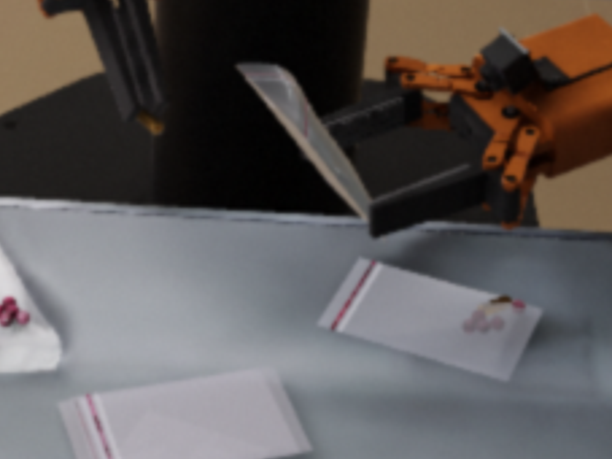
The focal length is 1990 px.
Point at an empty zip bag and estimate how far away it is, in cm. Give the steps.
Pixel: (187, 414)
Opposite edges: (86, 441), (290, 407)
Size in pixels = sqrt((290 - 86)^2 + (441 - 407)^2) = 207 px
True size: about 10.6 cm
Distance from the camera = focal length * true size / size in pixels = 1990 * 10.6 / 207 = 101.9 cm
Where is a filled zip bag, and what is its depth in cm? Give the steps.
Pixel: (373, 287)
Opposite edges: (339, 289), (525, 344)
Size in pixels = sqrt((525 - 339)^2 + (344 - 289)^2) = 194 px
True size: about 10.8 cm
Distance from the camera = focal length * true size / size in pixels = 1990 * 10.8 / 194 = 110.8 cm
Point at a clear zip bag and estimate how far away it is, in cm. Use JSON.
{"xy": [265, 76], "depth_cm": 105.4}
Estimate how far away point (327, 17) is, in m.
1.386
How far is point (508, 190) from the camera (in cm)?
105.0
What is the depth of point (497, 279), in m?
1.122
